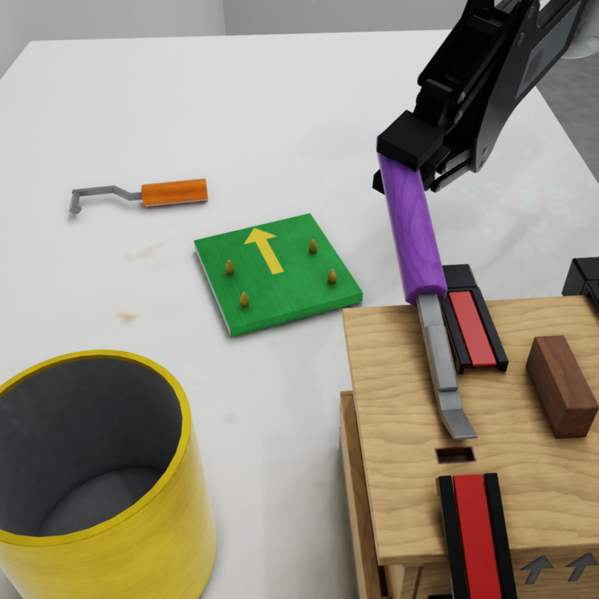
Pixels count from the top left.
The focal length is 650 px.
A string stretched from the pry bar @ (427, 277) to the bedplate @ (295, 250) would measure 18.1 centimeters.
The spot at pixel (524, 479) sits 18.6 centimeters from the camera.
The difference in camera distance, the pry bar @ (427, 277) minus the clip @ (484, 563), is 5.4 centimeters.
